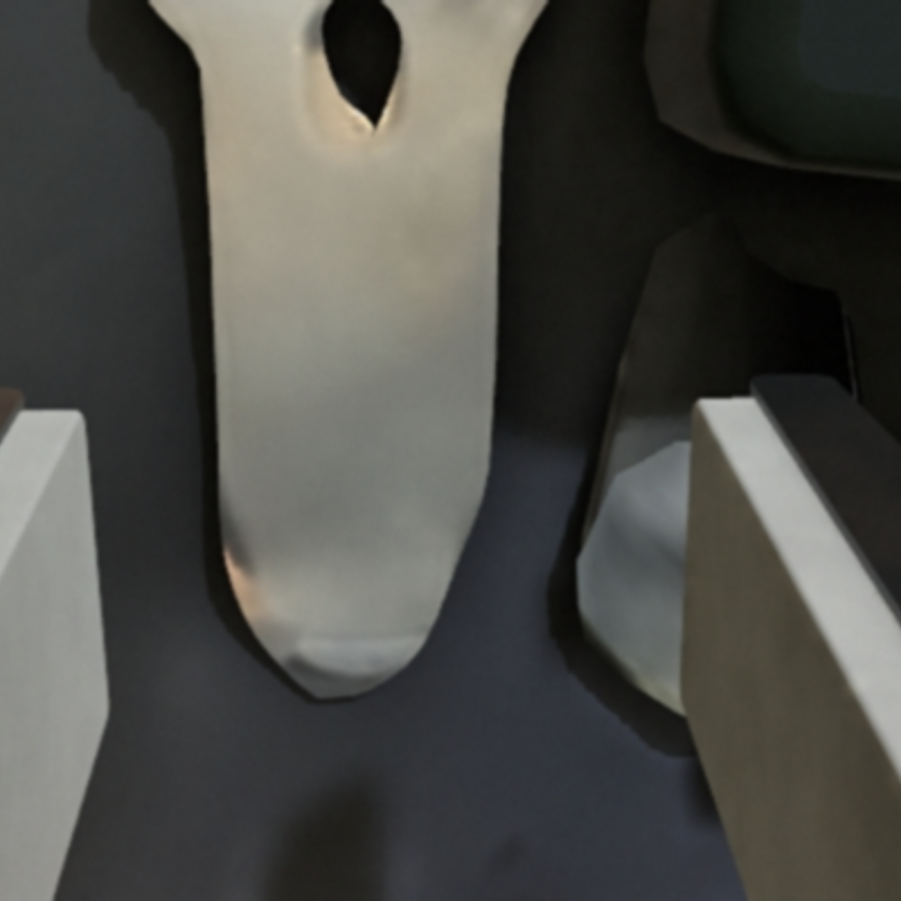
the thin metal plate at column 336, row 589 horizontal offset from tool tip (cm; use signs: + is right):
-0.5
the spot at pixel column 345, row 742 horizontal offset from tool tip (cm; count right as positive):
-0.4
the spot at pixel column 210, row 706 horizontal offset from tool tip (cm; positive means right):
-1.6
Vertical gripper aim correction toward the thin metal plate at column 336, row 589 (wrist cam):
down
